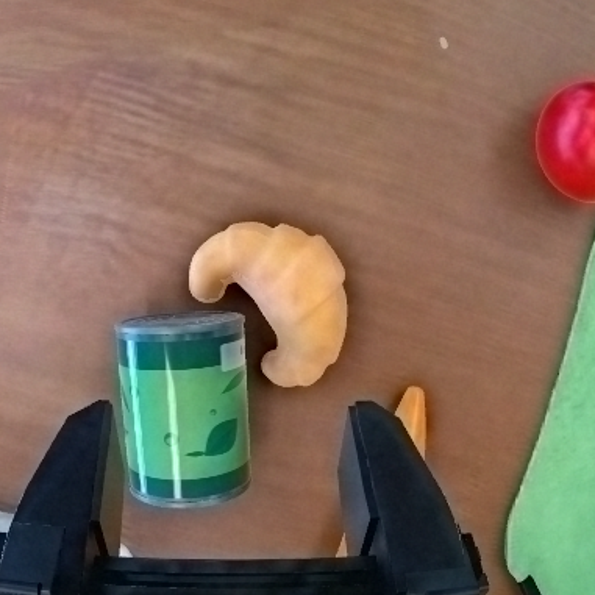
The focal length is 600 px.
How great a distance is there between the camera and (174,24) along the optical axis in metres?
0.22

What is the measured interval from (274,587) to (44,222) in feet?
0.56

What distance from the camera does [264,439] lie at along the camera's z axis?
0.23 m

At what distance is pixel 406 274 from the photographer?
231 mm

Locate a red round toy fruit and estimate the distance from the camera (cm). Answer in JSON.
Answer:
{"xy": [577, 141], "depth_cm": 19.3}

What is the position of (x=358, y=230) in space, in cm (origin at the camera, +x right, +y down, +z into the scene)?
(2.3, -2.5, 22.8)

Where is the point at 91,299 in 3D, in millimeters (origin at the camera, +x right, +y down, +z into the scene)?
(-79, 0, 222)

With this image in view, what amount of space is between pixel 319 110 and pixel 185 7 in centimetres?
6.7

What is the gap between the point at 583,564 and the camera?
0.25m

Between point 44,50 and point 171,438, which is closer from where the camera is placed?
point 171,438

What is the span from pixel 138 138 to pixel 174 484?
5.04 inches

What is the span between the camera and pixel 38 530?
0.314 feet

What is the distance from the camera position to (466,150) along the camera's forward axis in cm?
22.8

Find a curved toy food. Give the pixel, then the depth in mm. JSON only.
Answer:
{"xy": [306, 308], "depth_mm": 203}

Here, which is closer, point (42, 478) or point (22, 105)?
point (42, 478)

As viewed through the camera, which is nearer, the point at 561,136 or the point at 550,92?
the point at 561,136

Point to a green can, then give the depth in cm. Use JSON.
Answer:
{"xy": [199, 369], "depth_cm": 18.4}

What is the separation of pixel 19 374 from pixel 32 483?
0.13 m

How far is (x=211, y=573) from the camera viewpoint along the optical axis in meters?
0.10

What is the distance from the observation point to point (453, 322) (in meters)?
0.23
